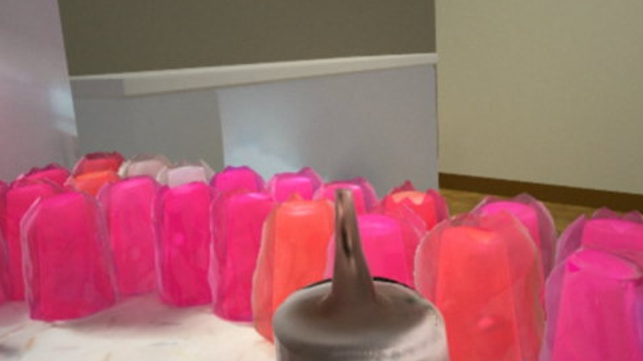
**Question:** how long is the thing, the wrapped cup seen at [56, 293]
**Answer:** Roughly 0.130 metres.

